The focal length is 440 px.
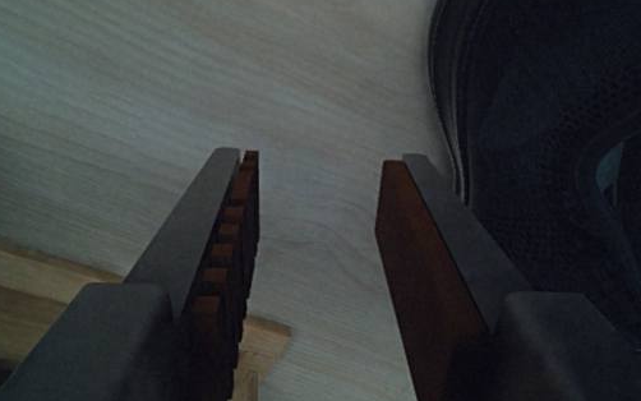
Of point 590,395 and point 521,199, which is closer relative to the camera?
point 590,395

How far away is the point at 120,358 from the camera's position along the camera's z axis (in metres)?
0.03

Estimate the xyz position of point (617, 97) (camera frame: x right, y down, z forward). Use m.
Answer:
(0.078, -0.027, 0.115)

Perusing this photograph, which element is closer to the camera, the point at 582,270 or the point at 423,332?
the point at 423,332

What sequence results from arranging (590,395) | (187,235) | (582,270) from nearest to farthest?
(590,395) → (187,235) → (582,270)

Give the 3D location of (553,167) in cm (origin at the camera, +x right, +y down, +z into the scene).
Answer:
(7.4, -1.0, 13.9)

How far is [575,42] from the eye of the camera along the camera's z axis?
12.6 centimetres

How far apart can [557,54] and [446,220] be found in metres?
0.11

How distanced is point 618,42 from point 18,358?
12.42 inches

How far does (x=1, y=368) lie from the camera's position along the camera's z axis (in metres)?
0.25

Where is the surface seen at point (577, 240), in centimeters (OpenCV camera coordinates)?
(8.3, 1.3, 14.3)

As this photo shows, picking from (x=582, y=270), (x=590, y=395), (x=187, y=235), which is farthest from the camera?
(x=582, y=270)

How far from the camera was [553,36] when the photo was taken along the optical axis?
0.13 meters

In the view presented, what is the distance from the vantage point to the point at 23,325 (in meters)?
0.24

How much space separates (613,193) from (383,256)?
7.91 inches

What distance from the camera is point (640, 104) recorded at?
108mm

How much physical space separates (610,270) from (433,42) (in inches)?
4.37

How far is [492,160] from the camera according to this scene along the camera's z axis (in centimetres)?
16.5

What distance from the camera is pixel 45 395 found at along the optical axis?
2.4 cm

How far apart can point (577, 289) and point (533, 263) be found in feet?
0.06

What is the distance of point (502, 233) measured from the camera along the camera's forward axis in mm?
172

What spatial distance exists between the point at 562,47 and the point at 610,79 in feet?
0.06

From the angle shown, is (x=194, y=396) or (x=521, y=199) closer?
(x=194, y=396)
